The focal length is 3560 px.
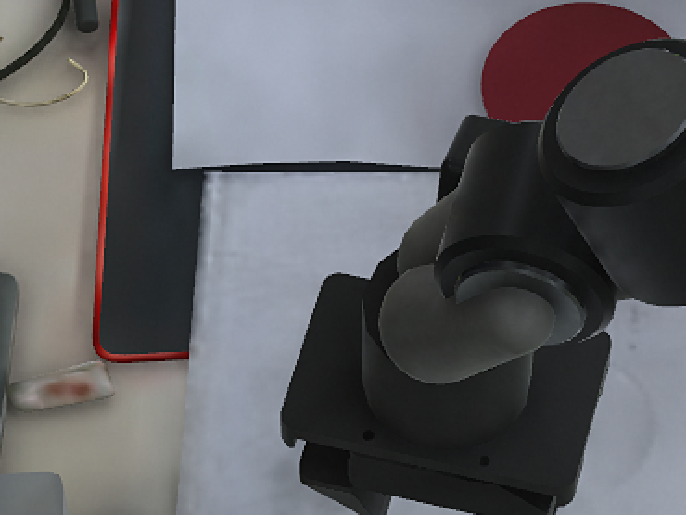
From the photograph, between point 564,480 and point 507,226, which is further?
point 564,480

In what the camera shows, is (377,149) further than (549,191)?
Yes

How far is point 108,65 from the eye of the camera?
1496 millimetres

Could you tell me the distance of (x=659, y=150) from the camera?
1.036 m

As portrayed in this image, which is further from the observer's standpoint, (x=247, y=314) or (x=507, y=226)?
(x=247, y=314)

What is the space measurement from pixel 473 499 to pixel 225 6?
1.224 ft

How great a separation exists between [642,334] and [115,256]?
0.215 meters

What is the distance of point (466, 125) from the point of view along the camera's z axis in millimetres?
1255

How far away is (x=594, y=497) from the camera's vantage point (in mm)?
1371

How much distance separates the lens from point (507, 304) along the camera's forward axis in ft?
3.578

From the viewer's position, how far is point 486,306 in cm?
109.5

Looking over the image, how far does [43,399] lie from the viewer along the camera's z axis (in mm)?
1400

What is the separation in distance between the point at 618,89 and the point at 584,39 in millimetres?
435

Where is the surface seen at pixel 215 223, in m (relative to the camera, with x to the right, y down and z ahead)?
(-0.052, -0.014, 1.447)

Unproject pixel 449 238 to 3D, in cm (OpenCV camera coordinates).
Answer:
(3.3, -0.6, 110.0)

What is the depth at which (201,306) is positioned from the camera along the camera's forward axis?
1424mm

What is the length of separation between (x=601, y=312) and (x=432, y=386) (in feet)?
0.261
